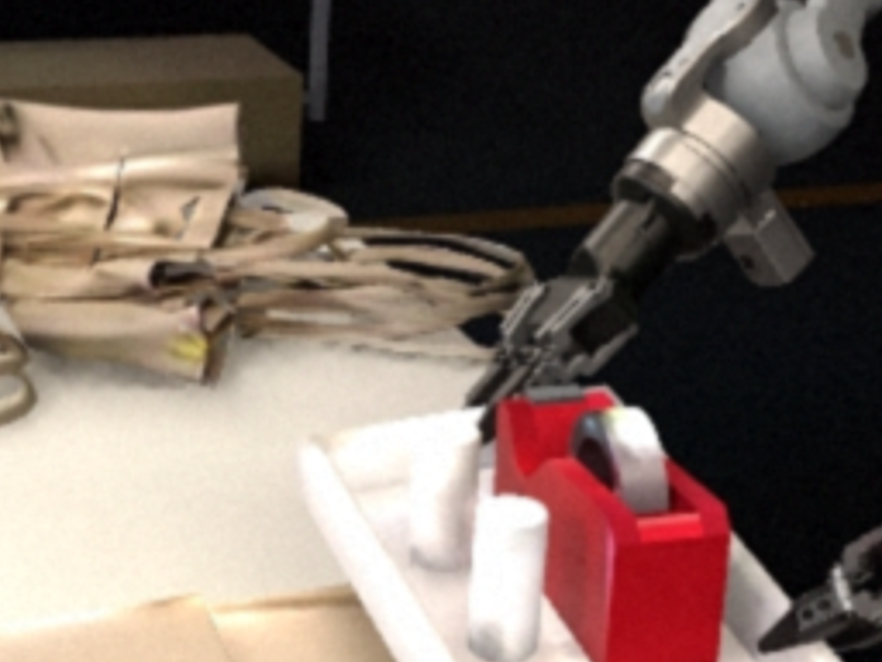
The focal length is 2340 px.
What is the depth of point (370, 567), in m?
1.195
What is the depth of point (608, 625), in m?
1.143
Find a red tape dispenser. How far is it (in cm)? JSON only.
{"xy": [642, 553], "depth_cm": 112.8}
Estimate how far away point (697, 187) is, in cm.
136.9
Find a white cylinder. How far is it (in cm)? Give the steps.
Position in the image: (504, 553)
Endpoints: (472, 578), (543, 582)
Size in the image = sqrt((543 - 472)^2 + (582 - 578)^2) = 71 px
True size ≈ 3.5 cm
Distance = focal length * true size / size in the image = 2340 * 3.5 / 71 = 115.4 cm
